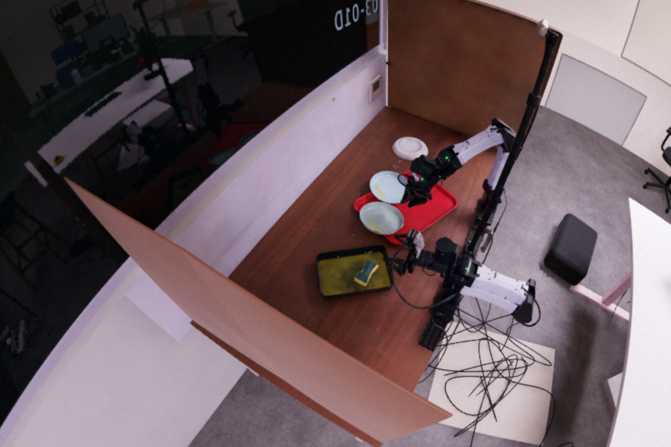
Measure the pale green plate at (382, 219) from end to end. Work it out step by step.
Actual span ≈ 17.9 cm
Edges: (360, 218), (403, 218)
Span in the image = 403 − 360 = 43 px
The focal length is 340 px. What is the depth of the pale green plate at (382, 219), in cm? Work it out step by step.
Distance = focal length × actual span / span in the image = 340 × 17.9 / 43 = 141.5 cm
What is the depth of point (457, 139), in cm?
165.7
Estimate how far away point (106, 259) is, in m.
0.832
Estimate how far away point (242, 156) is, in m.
1.131
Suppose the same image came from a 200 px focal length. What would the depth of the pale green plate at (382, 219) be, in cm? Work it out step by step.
Distance = focal length × actual span / span in the image = 200 × 17.9 / 43 = 83.3 cm
